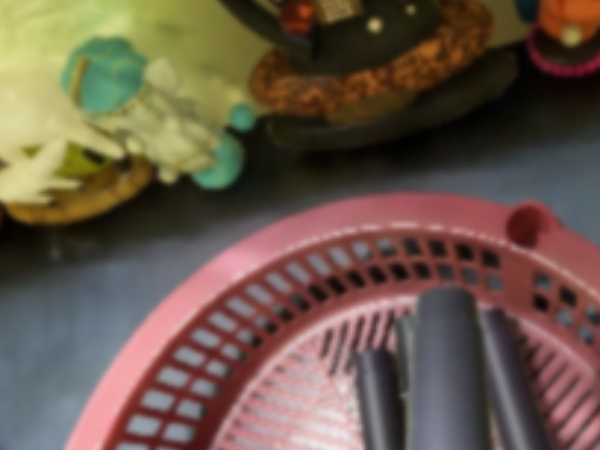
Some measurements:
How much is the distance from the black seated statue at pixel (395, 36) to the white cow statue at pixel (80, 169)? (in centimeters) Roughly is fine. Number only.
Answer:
23
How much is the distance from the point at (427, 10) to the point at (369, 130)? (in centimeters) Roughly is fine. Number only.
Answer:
8
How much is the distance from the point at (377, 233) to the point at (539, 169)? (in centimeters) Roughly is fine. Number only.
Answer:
12
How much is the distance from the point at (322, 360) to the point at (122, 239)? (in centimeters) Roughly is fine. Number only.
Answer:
18
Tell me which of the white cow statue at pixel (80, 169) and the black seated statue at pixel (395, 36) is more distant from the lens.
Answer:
white cow statue
